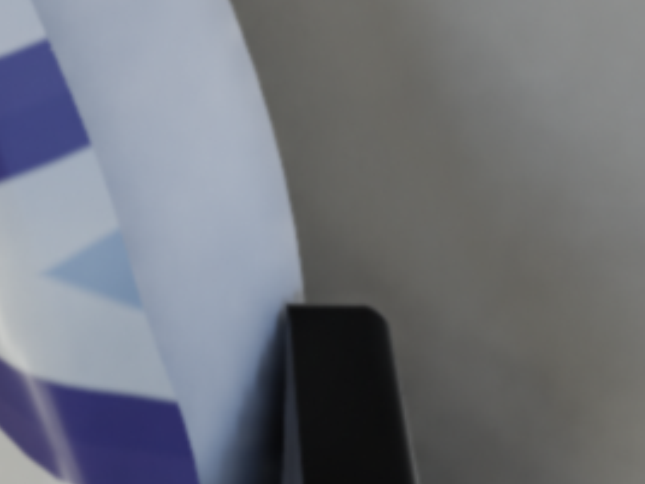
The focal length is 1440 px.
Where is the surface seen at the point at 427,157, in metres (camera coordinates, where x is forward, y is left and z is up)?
(0.110, -0.008, 0.006)

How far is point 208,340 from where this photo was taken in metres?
0.083

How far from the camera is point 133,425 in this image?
58 millimetres

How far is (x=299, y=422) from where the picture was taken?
0.272ft

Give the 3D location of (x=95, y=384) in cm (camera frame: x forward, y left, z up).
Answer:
(5.7, 0.9, -0.6)

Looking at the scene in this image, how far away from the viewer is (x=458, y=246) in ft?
0.366

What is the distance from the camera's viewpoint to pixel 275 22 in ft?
0.390

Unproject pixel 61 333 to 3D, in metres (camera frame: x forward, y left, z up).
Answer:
(0.056, 0.010, -0.004)

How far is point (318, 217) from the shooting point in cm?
12.4

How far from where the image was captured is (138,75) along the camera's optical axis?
3.11 inches

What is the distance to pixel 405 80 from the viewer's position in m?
0.109

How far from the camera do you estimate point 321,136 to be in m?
0.120
